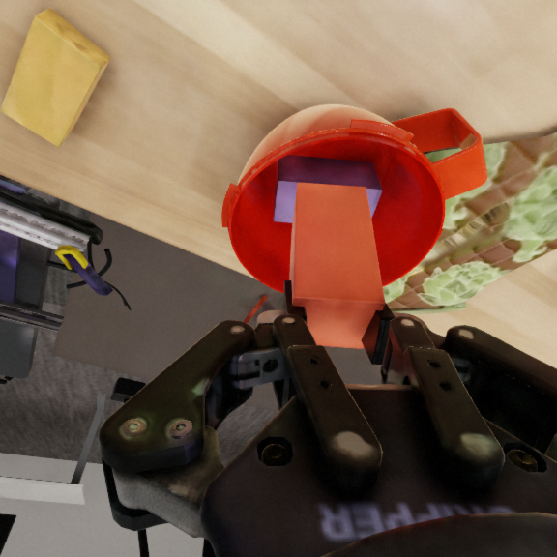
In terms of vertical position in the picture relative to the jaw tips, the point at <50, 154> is further up.
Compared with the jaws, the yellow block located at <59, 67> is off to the left.
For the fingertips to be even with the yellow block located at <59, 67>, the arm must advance 9.7 cm.
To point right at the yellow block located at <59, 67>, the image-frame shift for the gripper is up.
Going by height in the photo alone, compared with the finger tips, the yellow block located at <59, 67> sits higher.
